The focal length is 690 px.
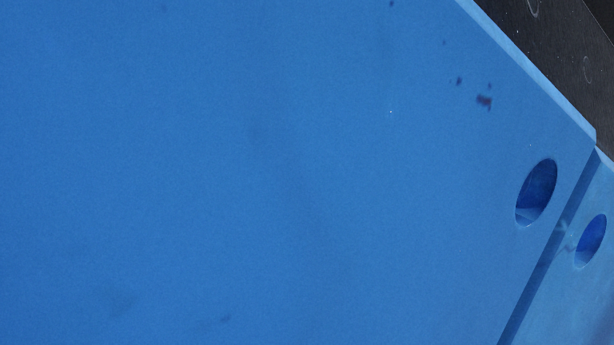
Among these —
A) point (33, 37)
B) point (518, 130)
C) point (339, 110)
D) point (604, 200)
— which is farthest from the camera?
point (604, 200)

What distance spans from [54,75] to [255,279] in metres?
0.11

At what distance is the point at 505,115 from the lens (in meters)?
0.32

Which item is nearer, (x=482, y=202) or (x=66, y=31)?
(x=66, y=31)

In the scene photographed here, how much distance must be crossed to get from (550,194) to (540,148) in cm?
4.3

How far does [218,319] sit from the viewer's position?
236 mm

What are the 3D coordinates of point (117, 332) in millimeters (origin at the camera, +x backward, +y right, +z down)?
(-208, -58, 49)

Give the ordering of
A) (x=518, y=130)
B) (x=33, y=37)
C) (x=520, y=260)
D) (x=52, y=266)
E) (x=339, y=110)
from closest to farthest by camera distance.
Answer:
(x=33, y=37), (x=52, y=266), (x=339, y=110), (x=518, y=130), (x=520, y=260)

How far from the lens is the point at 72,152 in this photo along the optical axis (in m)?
0.18

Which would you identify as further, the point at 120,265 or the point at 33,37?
the point at 120,265

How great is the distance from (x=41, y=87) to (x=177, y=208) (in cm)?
5.8

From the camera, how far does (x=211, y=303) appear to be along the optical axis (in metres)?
0.23

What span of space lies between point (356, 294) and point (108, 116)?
0.15 metres

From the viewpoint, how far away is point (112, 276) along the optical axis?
0.653 feet

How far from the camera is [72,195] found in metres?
0.18

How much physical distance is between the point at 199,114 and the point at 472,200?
0.566ft

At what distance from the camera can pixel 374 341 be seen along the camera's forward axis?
313 mm

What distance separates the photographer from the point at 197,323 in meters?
0.23

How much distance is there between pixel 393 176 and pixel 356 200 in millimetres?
22

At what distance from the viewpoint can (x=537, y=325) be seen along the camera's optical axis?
1.459ft

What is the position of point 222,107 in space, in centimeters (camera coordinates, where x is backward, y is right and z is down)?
(-20.5, -2.5, -1.9)

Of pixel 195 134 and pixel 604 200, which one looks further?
pixel 604 200

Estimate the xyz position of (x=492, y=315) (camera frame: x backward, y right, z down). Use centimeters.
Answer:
(-39.1, 10.6, 8.1)
